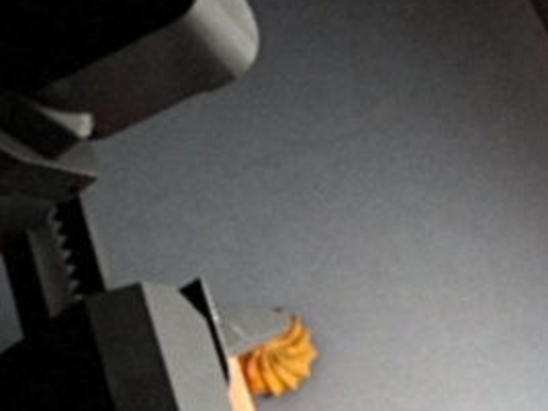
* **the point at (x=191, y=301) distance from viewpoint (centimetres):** 28.7
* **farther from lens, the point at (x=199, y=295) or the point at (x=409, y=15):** point at (x=409, y=15)
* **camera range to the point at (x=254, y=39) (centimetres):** 26.5
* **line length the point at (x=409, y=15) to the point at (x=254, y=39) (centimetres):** 42.1
